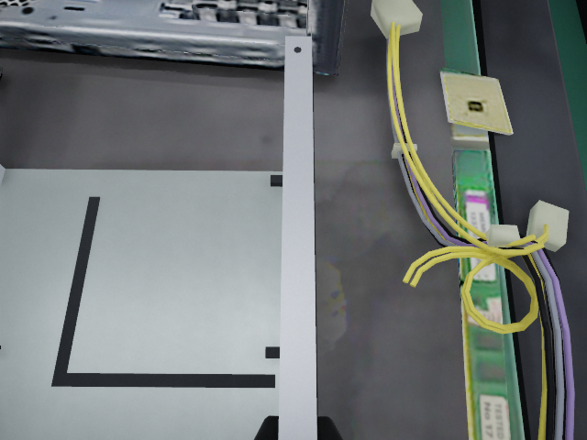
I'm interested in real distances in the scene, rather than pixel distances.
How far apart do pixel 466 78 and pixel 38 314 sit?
0.231m

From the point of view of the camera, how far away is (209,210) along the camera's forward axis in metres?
0.204

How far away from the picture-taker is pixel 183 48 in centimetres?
22.1

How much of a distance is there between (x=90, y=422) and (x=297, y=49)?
151mm

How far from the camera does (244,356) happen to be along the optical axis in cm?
18.0

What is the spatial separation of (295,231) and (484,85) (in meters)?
0.183

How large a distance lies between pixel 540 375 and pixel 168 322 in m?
0.154

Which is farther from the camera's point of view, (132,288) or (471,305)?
(132,288)

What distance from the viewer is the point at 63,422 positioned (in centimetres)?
17.0

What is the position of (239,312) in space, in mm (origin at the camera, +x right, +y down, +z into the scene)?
(-22, 38, 186)

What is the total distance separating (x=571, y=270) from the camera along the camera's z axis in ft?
0.664

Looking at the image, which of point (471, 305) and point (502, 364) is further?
point (502, 364)

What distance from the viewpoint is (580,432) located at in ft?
0.582

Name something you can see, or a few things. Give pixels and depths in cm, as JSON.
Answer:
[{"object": "tan cpu chip", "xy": [472, 96], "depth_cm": 23.4}]

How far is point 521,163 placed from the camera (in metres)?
0.225

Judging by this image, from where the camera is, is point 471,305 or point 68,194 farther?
point 68,194

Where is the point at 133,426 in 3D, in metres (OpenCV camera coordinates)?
(-0.060, 0.077, 0.169)

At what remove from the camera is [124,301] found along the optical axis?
188mm
